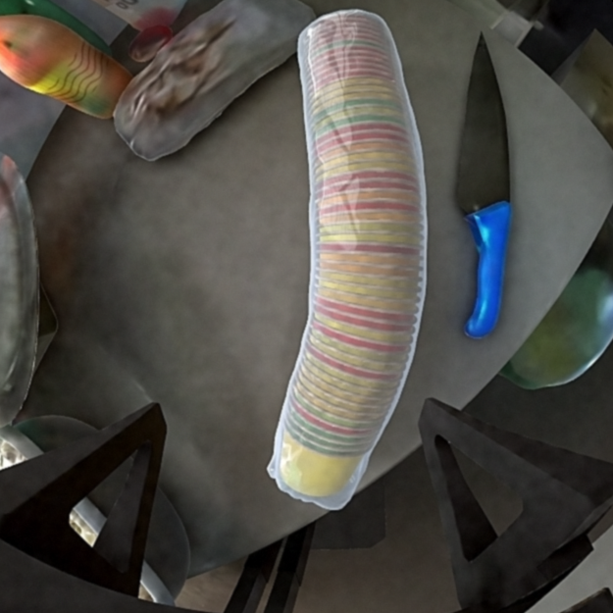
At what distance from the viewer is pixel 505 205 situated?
0.24 meters

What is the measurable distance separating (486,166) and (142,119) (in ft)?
1.24

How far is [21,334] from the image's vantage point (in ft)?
0.68

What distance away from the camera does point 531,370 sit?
1.289 ft

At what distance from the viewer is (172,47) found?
9.97 inches

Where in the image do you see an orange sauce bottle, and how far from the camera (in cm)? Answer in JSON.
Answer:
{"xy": [69, 65], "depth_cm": 18.5}

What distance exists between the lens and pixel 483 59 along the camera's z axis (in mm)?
228

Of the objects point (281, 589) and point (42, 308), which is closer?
point (42, 308)

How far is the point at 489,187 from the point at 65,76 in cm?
47.4

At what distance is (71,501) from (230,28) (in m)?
0.42

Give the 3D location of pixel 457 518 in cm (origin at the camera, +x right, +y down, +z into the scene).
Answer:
(5.0, 6.9, 7.5)

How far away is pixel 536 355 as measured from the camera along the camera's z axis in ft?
1.22

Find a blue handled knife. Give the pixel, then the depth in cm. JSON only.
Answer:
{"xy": [487, 192], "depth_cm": 24.8}

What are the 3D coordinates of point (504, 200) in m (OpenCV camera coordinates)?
(0.196, -0.103, 0.244)

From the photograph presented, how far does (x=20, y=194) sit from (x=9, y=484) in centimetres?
32.4

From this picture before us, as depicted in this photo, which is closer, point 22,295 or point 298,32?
point 22,295

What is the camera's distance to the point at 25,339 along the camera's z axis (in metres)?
0.21

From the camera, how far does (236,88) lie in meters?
0.26

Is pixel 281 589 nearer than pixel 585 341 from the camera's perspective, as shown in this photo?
No
